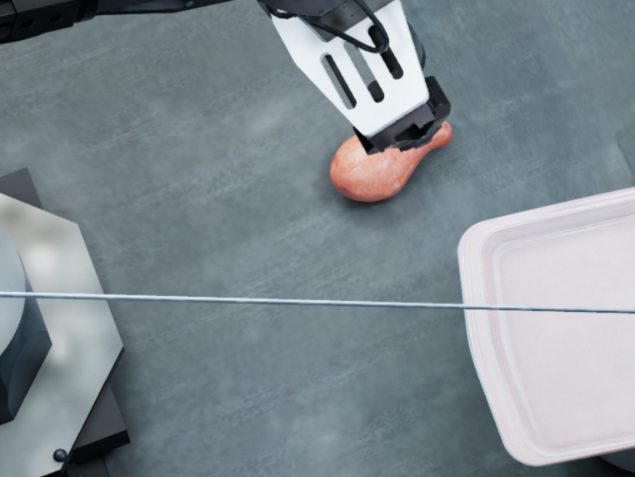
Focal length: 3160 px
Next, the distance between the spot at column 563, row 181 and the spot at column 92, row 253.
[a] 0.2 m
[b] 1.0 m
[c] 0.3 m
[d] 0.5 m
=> [c] 0.3 m
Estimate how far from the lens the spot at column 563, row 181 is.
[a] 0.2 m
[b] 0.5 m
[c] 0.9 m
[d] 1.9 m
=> [d] 1.9 m
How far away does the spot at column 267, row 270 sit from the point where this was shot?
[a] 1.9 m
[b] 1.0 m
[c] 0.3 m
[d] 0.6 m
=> [a] 1.9 m
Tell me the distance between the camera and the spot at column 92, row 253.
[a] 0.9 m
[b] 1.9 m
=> [b] 1.9 m
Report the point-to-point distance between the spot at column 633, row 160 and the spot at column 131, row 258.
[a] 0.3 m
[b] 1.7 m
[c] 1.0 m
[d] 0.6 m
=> [a] 0.3 m
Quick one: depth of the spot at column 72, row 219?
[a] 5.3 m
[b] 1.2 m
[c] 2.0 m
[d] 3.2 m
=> [c] 2.0 m
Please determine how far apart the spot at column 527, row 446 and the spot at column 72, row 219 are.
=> 0.4 m
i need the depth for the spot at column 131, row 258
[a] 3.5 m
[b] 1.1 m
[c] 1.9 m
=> [c] 1.9 m
